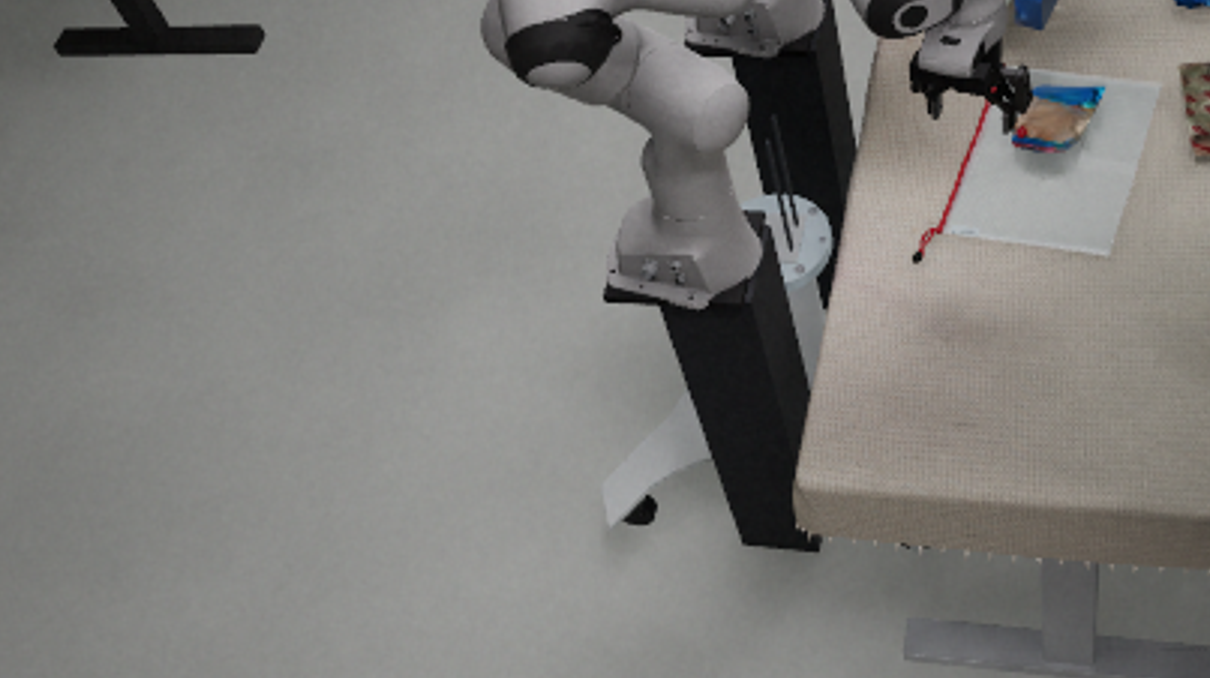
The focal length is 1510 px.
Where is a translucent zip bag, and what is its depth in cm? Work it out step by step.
Position in the image: (1103, 175)
Edge pixels: (967, 150), (1125, 200)
Span in the image = sqrt((1125 - 967)^2 + (200 - 150)^2) = 166 px
Actual span: about 23.6 cm
Distance = focal length * actual span / span in the image = 1510 * 23.6 / 166 = 214.7 cm
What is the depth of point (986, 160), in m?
2.143
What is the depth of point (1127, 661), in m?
2.403
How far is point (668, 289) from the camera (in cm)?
211.9
